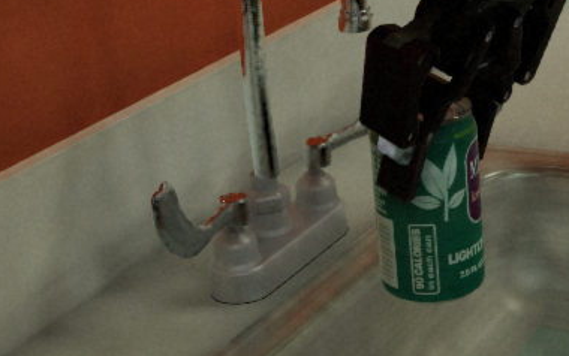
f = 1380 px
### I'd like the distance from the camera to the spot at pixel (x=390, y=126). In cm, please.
65.5 cm

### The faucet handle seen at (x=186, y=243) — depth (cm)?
80.4 cm

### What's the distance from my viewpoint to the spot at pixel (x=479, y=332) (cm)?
101.6 cm

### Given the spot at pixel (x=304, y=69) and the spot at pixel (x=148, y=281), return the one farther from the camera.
The spot at pixel (x=304, y=69)

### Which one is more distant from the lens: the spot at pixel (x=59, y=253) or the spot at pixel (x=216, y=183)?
The spot at pixel (x=216, y=183)

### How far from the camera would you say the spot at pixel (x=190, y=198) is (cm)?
99.1 cm

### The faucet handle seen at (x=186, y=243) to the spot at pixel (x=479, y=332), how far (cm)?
30.2 cm

